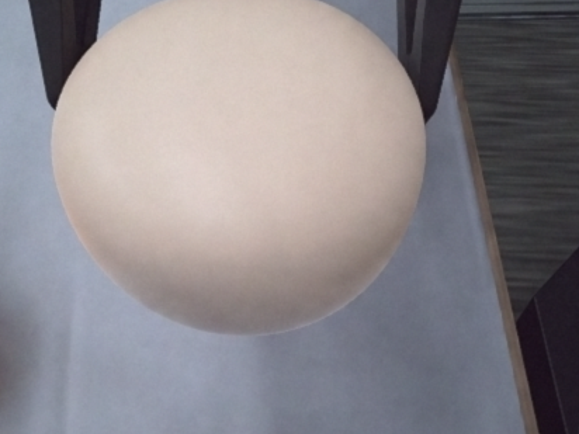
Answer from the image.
how far is the surface at <224, 326> in front of gripper along the direction its pointing
In inches, please. Digits only. -> 0.7
How far must I translate sideways so my jaws align with the surface at <224, 326>? In inches, please. -> left: 0.2
